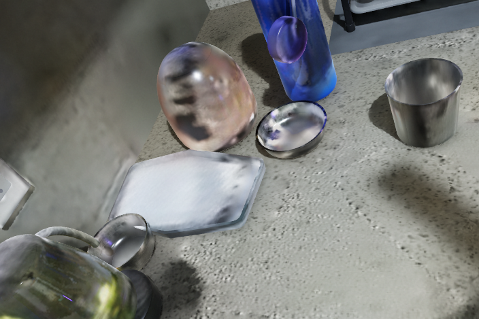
- Planning a pinch grasp on the small steel cup: how wide is it in metres? Just the number.
= 0.085
- 0.066 m wide hole, the pinkish-brown dome pass or not
= Nope.
- Give me the direct distance from the blue water bottle at (306, 68) to the pinkish-brown dome at (224, 113). In metres, please. Just the number.
= 0.147
- If you measured the small steel cup with a tape, what would you get along its longest side in metres? Just the number.
= 0.119
- Between the blue water bottle at (306, 68) and the small steel cup, which is further from where the shot was taken?
= blue water bottle
